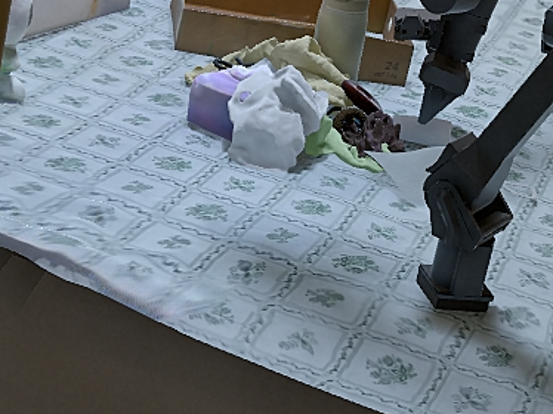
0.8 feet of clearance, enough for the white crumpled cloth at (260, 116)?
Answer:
Yes.
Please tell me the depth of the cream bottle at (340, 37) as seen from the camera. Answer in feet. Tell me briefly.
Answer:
It's roughly 7.3 feet from the lens.
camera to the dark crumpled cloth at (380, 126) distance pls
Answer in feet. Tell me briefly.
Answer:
That's 6.9 feet.
